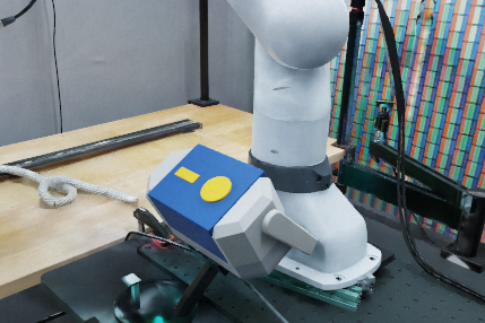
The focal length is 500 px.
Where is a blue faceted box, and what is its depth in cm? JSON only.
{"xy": [193, 207], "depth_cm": 57.0}
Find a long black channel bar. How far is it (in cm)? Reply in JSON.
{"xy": [28, 163], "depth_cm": 117.6}
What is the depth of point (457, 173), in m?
1.410
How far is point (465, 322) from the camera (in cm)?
65.7
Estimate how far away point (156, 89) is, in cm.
174.8
